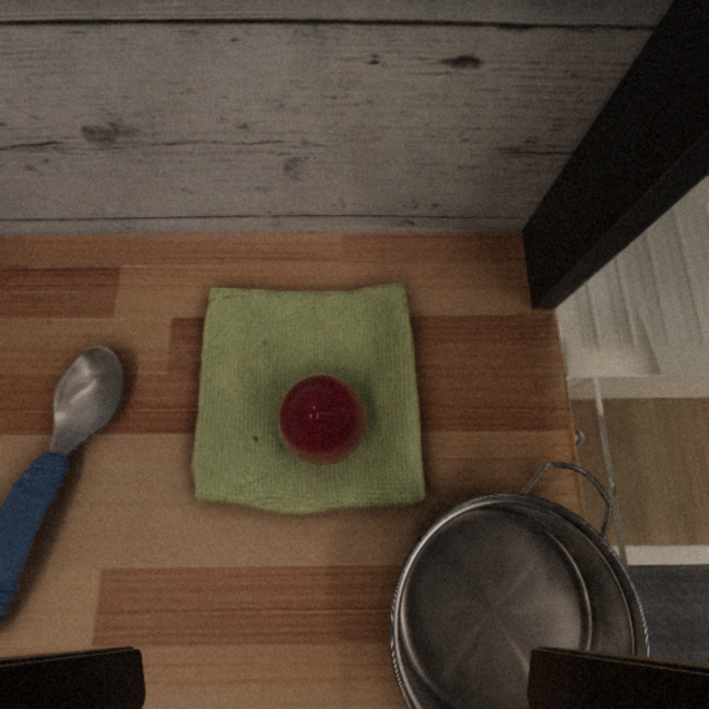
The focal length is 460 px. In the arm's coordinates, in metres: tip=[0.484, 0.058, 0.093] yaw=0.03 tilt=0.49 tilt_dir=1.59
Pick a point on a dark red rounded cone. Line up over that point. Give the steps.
Dark red rounded cone: pixel (330, 437)
Spot straight below the gripper: (344, 565)
Gap right in the image ~ -0.006 m
Gap up in the image ~ 0.053 m
Image right, in the arm's axes = (cos(yaw), sin(yaw)) = (cos(0.03), sin(0.03)) = (1.000, 0.030)
Image up, in the arm's axes = (-sin(yaw), cos(yaw)) = (-0.030, 1.000)
Move = gap right * image right + gap up * image up = -0.006 * (1.000, 0.030) + 0.053 * (-0.030, 1.000) = (-0.008, 0.053) m
Goal = tip + move = (0.484, 0.058) + (-0.008, 0.053) = (0.476, 0.111) m
Distance to move = sqrt((-0.008)**2 + 0.053**2) = 0.054 m
Lined up before moving (within 0.02 m)? 0.054 >= 0.02, so no
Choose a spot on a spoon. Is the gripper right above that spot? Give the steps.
Spoon: pixel (22, 510)
Spot straight below the gripper: (344, 565)
Gap right in the image ~ -0.139 m
Gap up in the image ~ 0.023 m
Image right, in the arm's axes = (cos(yaw), sin(yaw)) = (cos(0.03), sin(0.03)) = (1.000, 0.030)
Image up, in the arm's axes = (-sin(yaw), cos(yaw)) = (-0.030, 1.000)
Move = gap right * image right + gap up * image up = -0.139 * (1.000, 0.030) + 0.023 * (-0.030, 1.000) = (-0.140, 0.019) m
Goal = tip + move = (0.484, 0.058) + (-0.140, 0.019) = (0.344, 0.077) m
Distance to move = sqrt((-0.140)**2 + 0.019**2) = 0.141 m
Lined up (within 0.02 m)? 0.141 >= 0.02, so no
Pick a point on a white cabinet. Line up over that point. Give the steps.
White cabinet: pixel (687, 553)
Spot straight below the gripper: (344, 565)
Gap right in the image ~ 0.239 m
Gap up in the image ~ -0.009 m (as if seen from straight overhead; perspective puts the point's pixel above the landing spot)
Image right, in the arm's axes = (cos(yaw), sin(yaw)) = (cos(0.03), sin(0.03)) = (1.000, 0.030)
Image up, in the arm's axes = (-sin(yaw), cos(yaw)) = (-0.030, 1.000)
Move = gap right * image right + gap up * image up = 0.239 * (1.000, 0.030) + (-0.009) * (-0.030, 1.000) = (0.239, -0.002) m
Goal = tip + move = (0.484, 0.058) + (0.239, -0.002) = (0.723, 0.056) m
Distance to move = sqrt(0.239**2 + (-0.002)**2) = 0.239 m
Lined up before moving (within 0.02 m)? 0.239 >= 0.02, so no
